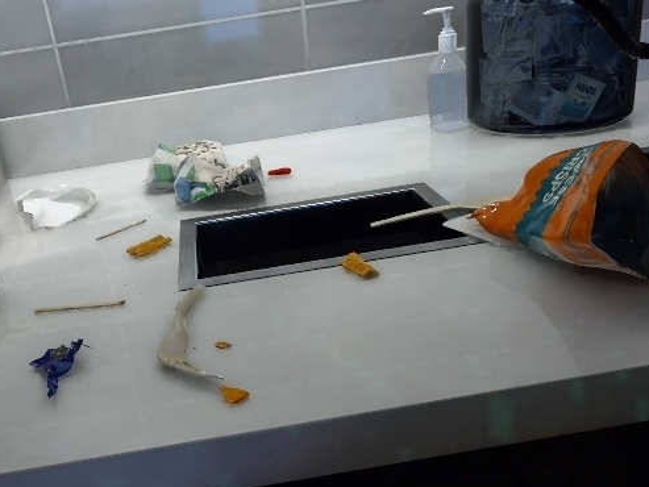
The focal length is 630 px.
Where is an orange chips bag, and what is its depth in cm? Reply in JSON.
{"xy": [570, 194], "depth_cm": 47.6}
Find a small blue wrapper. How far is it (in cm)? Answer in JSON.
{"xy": [58, 356], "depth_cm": 46.2}
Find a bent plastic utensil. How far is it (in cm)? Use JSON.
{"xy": [167, 354], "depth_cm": 45.0}
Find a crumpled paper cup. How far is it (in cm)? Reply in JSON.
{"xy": [200, 182], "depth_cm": 75.8}
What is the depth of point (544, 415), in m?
0.380
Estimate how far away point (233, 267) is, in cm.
106.4
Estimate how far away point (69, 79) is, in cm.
102.1
